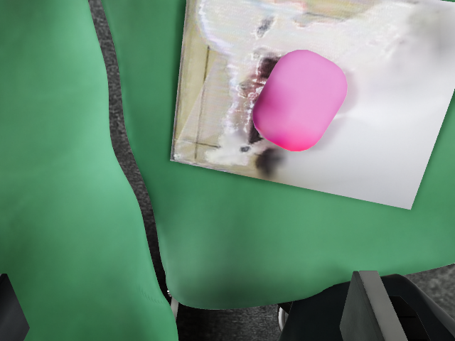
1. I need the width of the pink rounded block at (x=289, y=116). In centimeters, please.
I'd say 7.8cm.
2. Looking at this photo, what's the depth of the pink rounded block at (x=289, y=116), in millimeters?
About 402mm from the camera.
